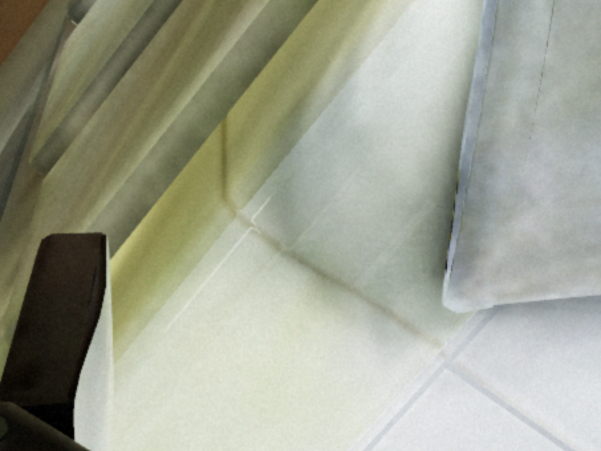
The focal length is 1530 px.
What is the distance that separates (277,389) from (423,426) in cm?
3.5

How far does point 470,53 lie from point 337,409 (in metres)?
0.08

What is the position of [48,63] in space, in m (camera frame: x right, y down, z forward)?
(-0.143, -0.092, 0.860)

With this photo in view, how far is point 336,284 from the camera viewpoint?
0.982 ft

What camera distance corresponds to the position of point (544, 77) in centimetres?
27.4

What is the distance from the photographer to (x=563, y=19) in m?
0.27

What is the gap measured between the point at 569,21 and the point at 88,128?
251mm

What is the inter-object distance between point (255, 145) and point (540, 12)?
0.06m

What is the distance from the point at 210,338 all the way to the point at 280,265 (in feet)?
0.07

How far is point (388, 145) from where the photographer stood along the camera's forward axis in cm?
28.4

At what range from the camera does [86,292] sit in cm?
13.9

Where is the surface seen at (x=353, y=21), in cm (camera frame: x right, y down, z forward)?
(1.0, -3.9, 28.9)

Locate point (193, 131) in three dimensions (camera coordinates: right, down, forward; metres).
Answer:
(-0.027, -0.024, 0.389)

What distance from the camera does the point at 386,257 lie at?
299 millimetres

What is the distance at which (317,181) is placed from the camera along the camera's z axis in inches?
11.27

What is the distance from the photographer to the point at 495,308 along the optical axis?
0.31 m

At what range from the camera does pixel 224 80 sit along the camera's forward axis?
0.38 meters
